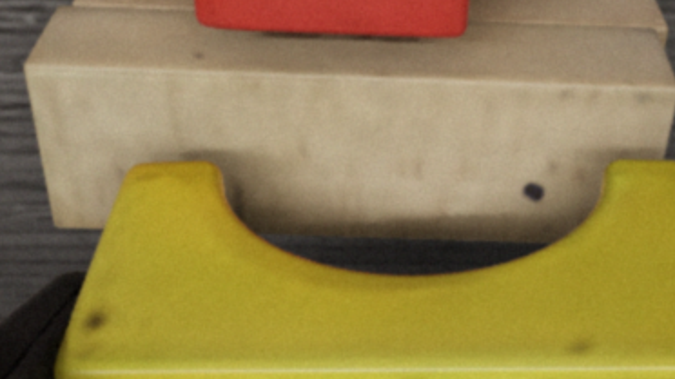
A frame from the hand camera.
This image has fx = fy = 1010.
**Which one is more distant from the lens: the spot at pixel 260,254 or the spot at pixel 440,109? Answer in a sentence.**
The more distant is the spot at pixel 440,109.

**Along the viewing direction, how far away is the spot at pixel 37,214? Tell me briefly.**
Maybe 18.8 cm.

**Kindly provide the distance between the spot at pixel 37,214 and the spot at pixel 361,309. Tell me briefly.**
11.6 cm

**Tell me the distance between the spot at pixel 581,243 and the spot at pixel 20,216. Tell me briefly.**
approx 12.5 cm

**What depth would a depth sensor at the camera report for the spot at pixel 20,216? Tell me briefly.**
Approximately 18.8 cm.

